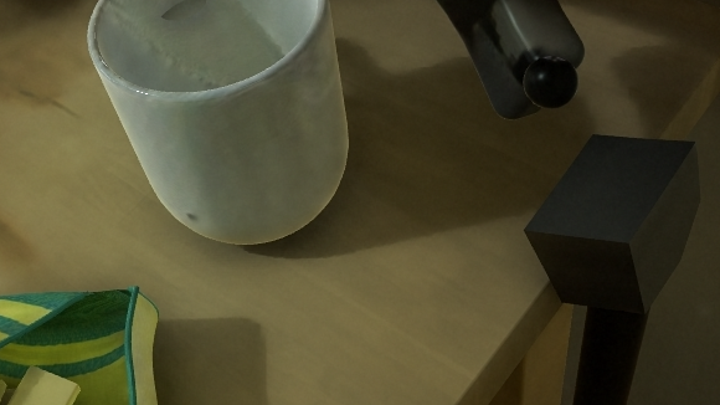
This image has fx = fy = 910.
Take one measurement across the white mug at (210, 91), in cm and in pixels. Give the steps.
Real span ≈ 7.6 cm
Edge pixels: (114, 106), (340, 73)
Span in the image = √((340 − 114)² + (106 − 73)²) = 228 px
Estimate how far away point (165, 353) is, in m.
0.334
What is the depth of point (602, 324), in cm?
34.5
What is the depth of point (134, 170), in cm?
39.6
